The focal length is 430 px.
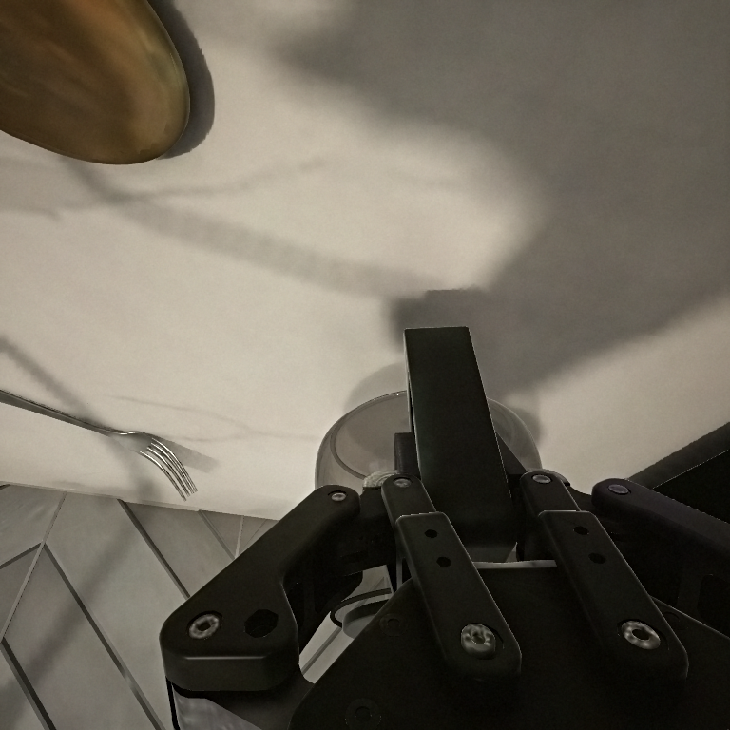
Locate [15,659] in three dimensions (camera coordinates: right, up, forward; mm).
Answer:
(-236, -199, 293)

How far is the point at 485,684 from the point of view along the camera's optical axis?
6.1 cm

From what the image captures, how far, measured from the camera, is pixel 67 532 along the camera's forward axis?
34.7cm

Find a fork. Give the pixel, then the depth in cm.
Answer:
(128, 441), 30.6 cm

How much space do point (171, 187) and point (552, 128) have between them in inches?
5.81

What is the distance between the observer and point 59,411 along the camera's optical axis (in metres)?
0.281

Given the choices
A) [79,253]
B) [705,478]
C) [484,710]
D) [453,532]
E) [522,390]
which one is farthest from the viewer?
[705,478]

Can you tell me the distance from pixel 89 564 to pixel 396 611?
359mm

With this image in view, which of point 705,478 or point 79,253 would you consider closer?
point 79,253

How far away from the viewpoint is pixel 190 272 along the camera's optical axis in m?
0.203

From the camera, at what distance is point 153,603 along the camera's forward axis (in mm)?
342

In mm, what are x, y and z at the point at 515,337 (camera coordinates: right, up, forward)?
(84, 15, 243)

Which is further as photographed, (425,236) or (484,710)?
(425,236)

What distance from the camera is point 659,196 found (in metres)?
0.181

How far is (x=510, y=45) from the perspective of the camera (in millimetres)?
140

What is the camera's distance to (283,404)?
28.4 cm

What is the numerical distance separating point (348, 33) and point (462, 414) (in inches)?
4.99

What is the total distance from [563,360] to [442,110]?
0.539ft
